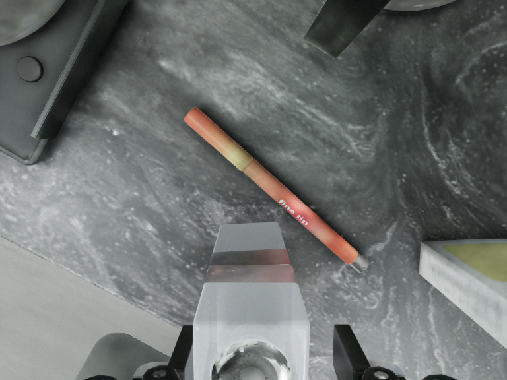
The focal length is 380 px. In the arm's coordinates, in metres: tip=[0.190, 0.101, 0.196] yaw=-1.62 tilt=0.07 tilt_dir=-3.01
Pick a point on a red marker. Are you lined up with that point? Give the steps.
Red marker: at (325, 237)
Going straight down, the gripper lands at: (259, 266)
Gap right in the image ≈ 0.049 m
Gap up in the image ≈ 0.020 m
Image right, in the arm's axes = (cos(yaw), sin(yaw)) = (cos(-1.62), sin(-1.62)) = (-0.049, -0.999)
Image up, in the arm's axes = (-sin(yaw), cos(yaw)) = (0.999, -0.049)
Move = gap right × image right + gap up × image up = 0.049 × (-0.049, -0.999) + 0.020 × (0.999, -0.049) = (0.018, -0.050) m
New position = tip + move = (0.190, 0.101) + (0.018, -0.050) = (0.208, 0.051) m
Length of the move = √(0.018² + (-0.050)²) = 0.053 m
Lined up (within 0.02 m)? 0.053 ≥ 0.02, so no
